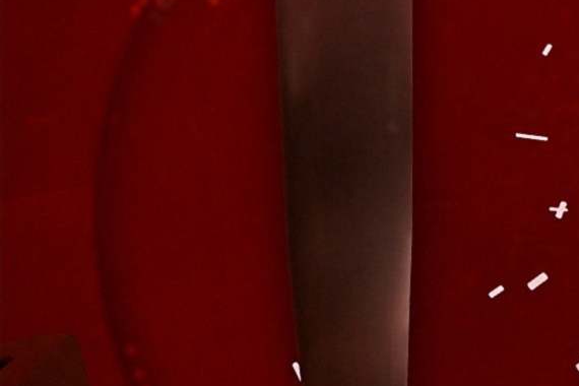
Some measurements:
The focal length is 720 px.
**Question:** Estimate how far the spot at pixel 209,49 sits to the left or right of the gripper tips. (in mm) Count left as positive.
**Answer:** 31

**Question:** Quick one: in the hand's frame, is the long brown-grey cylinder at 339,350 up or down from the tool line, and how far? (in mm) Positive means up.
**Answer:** -41

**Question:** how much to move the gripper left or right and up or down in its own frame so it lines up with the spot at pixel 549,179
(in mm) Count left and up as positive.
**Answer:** -50, -20

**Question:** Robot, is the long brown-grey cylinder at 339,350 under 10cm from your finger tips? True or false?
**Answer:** true

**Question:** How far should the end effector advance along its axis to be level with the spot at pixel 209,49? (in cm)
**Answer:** 9.8

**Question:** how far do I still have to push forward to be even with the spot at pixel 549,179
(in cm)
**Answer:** 7.7

